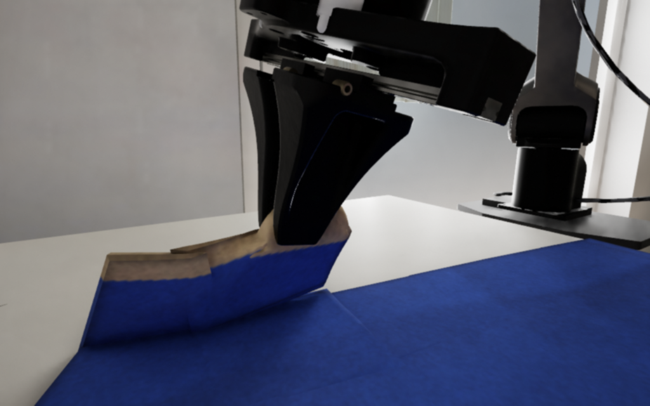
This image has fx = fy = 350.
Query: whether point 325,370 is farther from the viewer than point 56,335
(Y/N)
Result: N
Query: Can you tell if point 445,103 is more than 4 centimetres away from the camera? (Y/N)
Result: Y
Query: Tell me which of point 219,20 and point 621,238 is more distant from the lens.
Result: point 219,20
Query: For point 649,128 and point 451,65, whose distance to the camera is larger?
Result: point 649,128
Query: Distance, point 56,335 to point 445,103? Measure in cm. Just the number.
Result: 22.0
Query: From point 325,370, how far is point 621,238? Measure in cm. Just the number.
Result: 42.7
